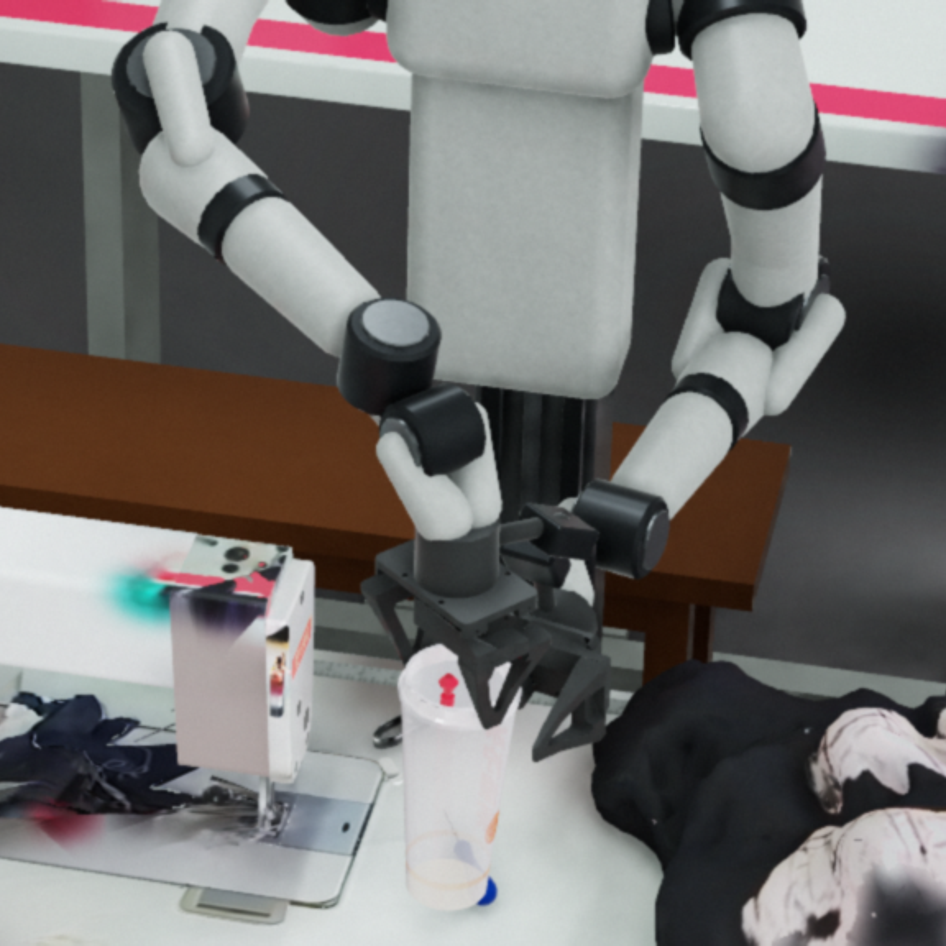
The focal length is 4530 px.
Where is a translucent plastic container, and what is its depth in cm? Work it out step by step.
Location: (436, 872)
Edges: (404, 805), (499, 812)
Size in pixels = sqrt((499 - 404)**2 + (812 - 805)**2) = 95 px
Real size ~ 6.6 cm
Depth = focal length * real size / size in pixels = 4530 * 6.6 / 95 = 314.7 cm
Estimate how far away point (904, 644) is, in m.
4.82
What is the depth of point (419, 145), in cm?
343.6
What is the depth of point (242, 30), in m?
3.20
